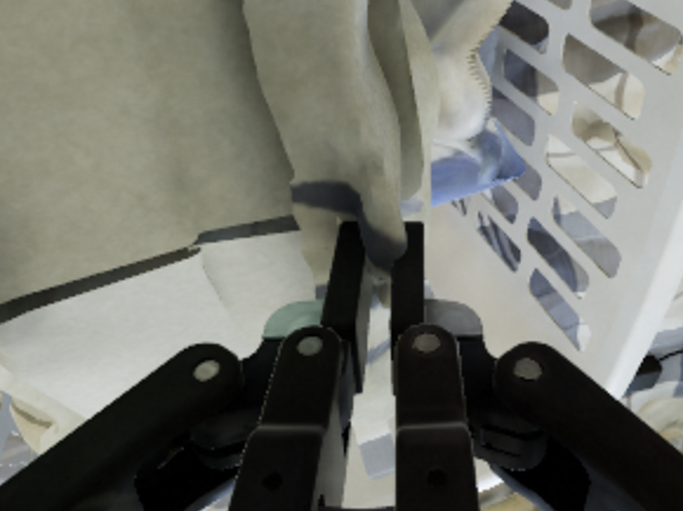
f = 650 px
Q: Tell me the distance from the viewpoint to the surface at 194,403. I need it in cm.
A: It's about 11.6 centimetres away.
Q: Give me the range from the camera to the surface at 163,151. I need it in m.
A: Approximately 0.162 metres.
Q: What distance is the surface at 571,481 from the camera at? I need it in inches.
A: I'd estimate 4.8 inches.
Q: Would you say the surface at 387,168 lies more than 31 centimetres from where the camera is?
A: Nope.
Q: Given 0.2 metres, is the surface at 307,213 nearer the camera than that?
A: Yep.
